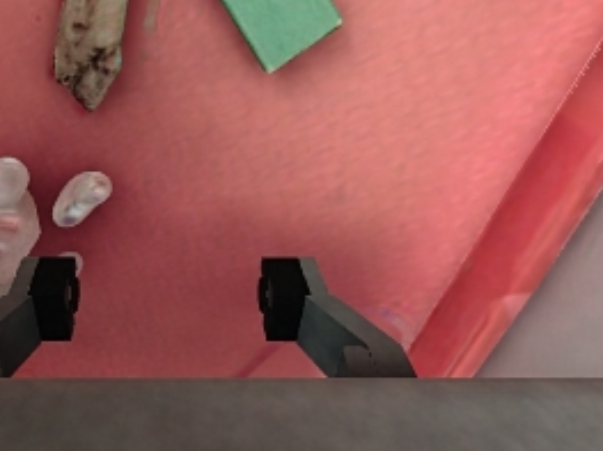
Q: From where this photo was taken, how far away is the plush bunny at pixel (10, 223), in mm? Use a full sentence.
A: The distance from the camera to the plush bunny at pixel (10, 223) is 148 millimetres.
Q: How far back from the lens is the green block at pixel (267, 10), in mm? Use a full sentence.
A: Seen from the camera, the green block at pixel (267, 10) lies at a depth of 155 millimetres.
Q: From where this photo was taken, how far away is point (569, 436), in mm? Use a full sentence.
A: The range from the camera to point (569, 436) is 102 millimetres.
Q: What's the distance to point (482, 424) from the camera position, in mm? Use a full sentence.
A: Looking through the camera, point (482, 424) is about 100 millimetres away.
